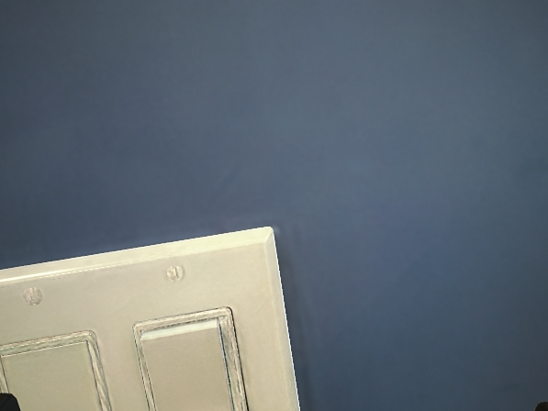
**Question:** i need the depth for the light switch rocker at (x=178, y=356)
I need it in inches. Leave out the unit.
**Answer:** 6.2

**Question:** Can you tell how far the spot at pixel (x=53, y=379) is from the camera (inches)? Leave out the unit.
**Answer:** 6.3

**Question:** Length of the straight line joining the light switch rocker at (x=178, y=356) and the spot at pixel (x=195, y=272) (inches)? Leave out the unit.
**Answer:** 1.1

**Question:** Range to the spot at pixel (x=195, y=272) (inches)? Leave out the unit.
**Answer:** 6.3

**Question:** How far back from the lens is the spot at pixel (x=4, y=286) (inches)? Leave out the unit.
**Answer:** 6.1

**Question:** From this vantage point, how far off is the spot at pixel (x=243, y=348) (inches)? Leave out the unit.
**Answer:** 6.5

**Question:** Say the depth of the spot at pixel (x=12, y=283). I need it in inches. Leave out the unit.
**Answer:** 6.1

